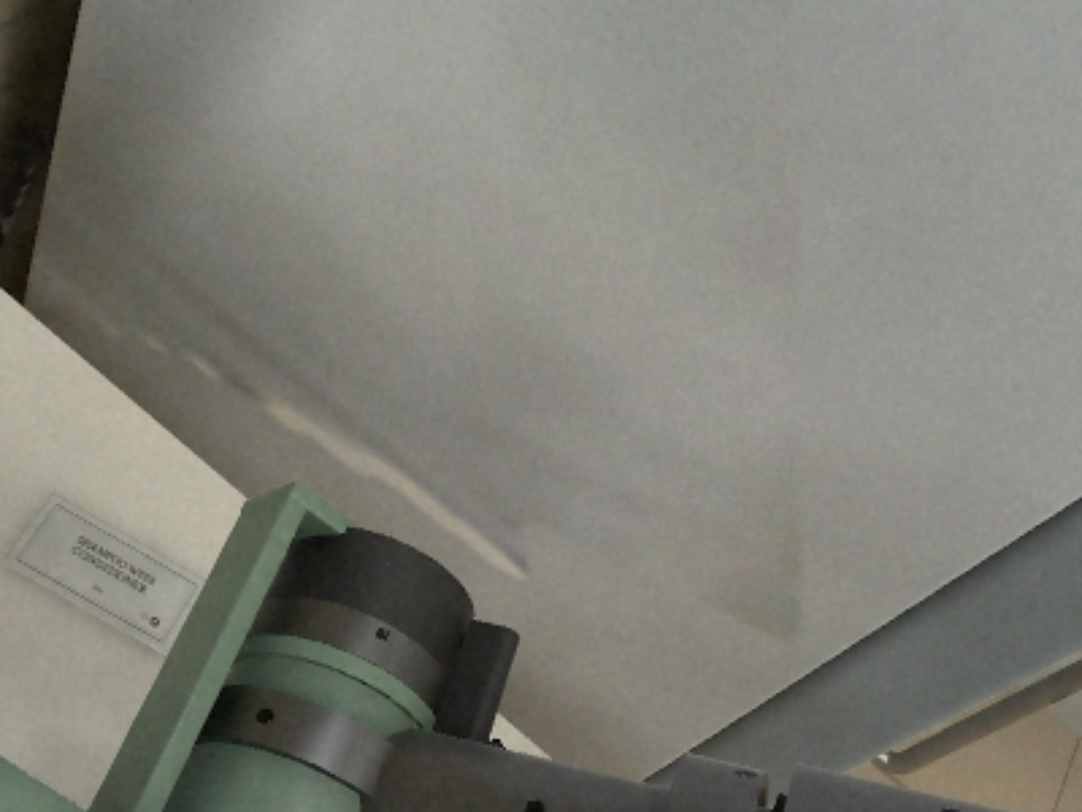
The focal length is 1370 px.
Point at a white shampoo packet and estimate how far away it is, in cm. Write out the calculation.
Location: (147, 583)
Endpoints: (84, 608), (126, 534)
Size in pixels = √((126 − 84)² + (608 − 534)²) = 85 px
Actual size ≈ 4.5 cm
Depth = focal length × actual size / size in pixels = 1370 × 4.5 / 85 = 72.5 cm
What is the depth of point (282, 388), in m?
1.017
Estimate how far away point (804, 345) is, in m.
0.724
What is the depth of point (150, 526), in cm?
71.5
